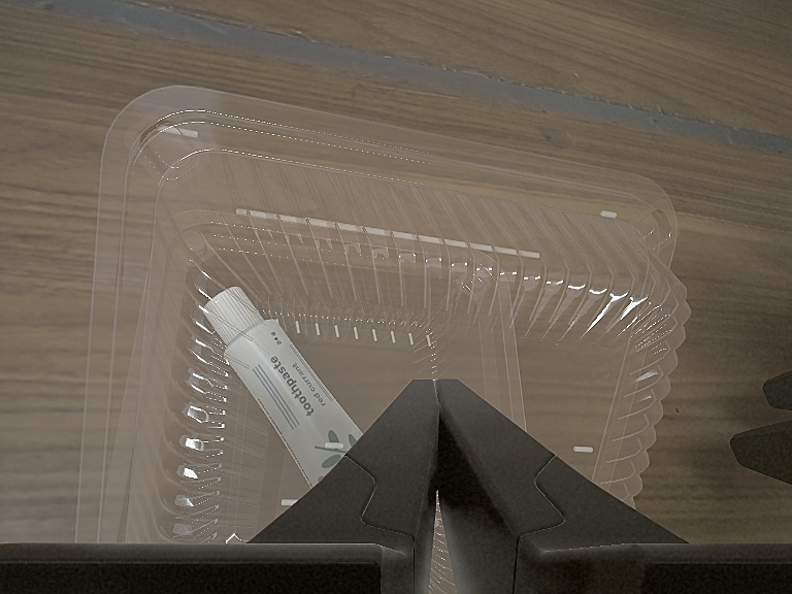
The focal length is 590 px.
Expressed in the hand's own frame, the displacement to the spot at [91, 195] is 137 millimetres left, 11 millimetres up and 154 millimetres forward.
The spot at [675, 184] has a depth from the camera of 369 millimetres.
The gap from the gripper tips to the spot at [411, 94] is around 262 millimetres.
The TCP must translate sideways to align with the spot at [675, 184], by 167 millimetres right.
